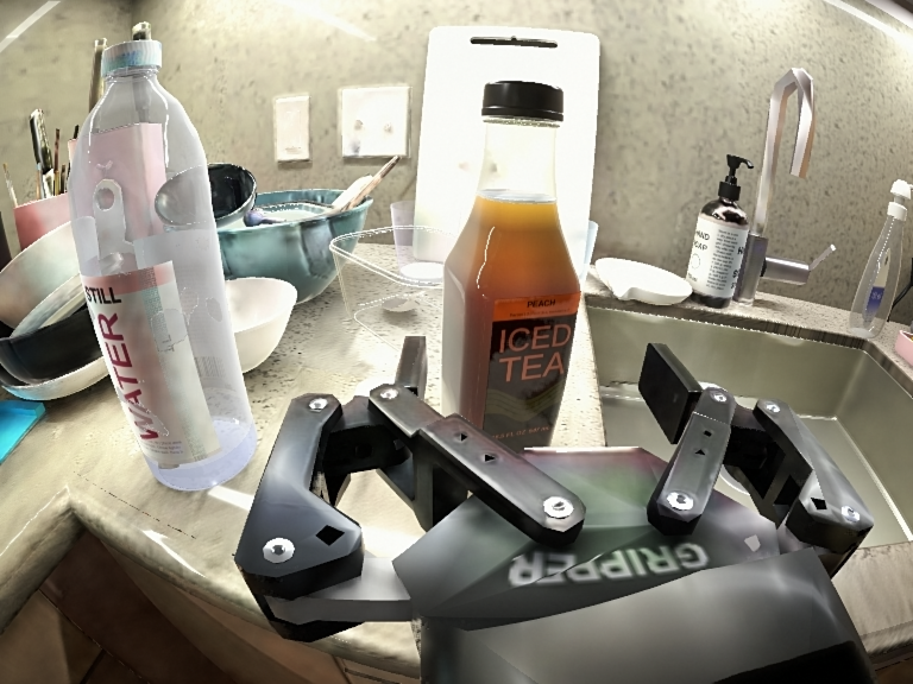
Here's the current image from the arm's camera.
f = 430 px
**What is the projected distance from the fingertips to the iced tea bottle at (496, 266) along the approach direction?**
about 0.035 metres

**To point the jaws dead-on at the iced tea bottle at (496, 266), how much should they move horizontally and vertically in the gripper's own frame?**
0.014 metres left, 0.024 metres up

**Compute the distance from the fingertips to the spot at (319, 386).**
about 0.219 metres

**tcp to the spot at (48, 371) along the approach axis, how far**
about 0.063 metres

